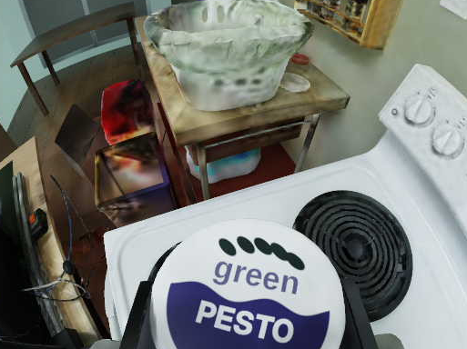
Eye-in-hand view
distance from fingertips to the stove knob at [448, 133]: 38 centimeters
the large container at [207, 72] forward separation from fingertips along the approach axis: 43 centimeters
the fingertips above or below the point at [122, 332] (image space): above
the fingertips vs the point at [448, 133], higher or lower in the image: lower
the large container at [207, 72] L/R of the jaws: left
